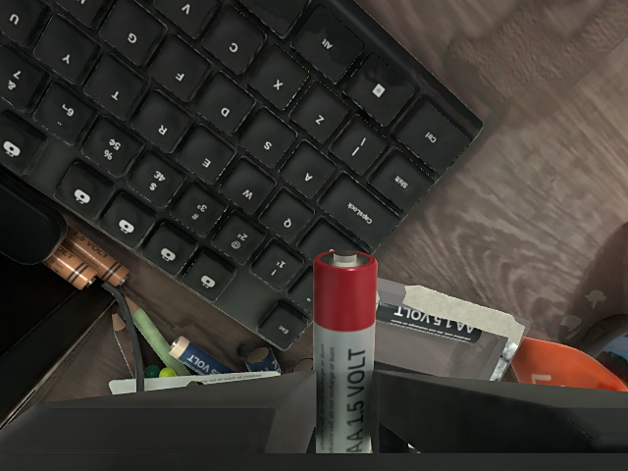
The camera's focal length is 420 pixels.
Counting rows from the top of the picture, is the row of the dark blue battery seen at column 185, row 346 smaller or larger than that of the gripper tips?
smaller
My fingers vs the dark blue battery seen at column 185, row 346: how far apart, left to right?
left 6.9 centimetres
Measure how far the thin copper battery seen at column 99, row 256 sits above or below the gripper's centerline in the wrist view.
up 2.2 centimetres
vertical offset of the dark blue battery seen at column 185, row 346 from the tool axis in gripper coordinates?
down 2.5 centimetres
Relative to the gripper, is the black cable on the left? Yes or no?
yes
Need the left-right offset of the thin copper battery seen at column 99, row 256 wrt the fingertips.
left 10.2 centimetres
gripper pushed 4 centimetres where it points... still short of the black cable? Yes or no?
yes
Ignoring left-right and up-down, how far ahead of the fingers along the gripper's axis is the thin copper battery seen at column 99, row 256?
8.7 centimetres
